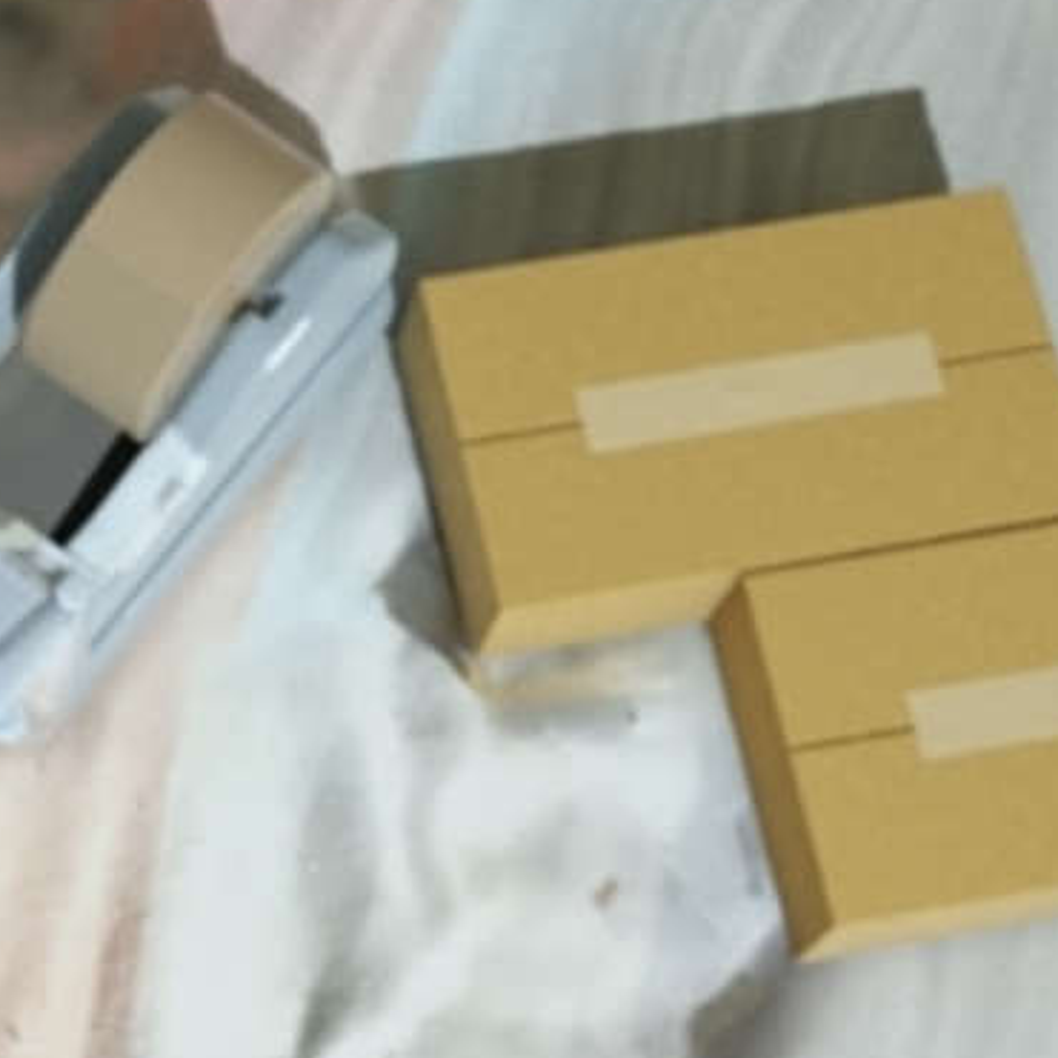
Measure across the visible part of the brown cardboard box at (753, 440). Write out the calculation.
True size ≈ 11.7 cm
Edge pixels: (717, 231), (776, 568)
Size in the image = √((776 - 717)² + (568 - 231)²) = 342 px
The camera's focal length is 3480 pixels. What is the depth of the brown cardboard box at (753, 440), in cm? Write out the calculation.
Depth = focal length × true size / size in the image = 3480 × 11.7 / 342 = 119.1 cm
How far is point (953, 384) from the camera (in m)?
1.137
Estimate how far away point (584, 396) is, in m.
1.129
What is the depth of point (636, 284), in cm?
114.4
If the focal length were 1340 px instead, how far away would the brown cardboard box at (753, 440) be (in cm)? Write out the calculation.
Depth = focal length × true size / size in the image = 1340 × 11.7 / 342 = 45.8 cm
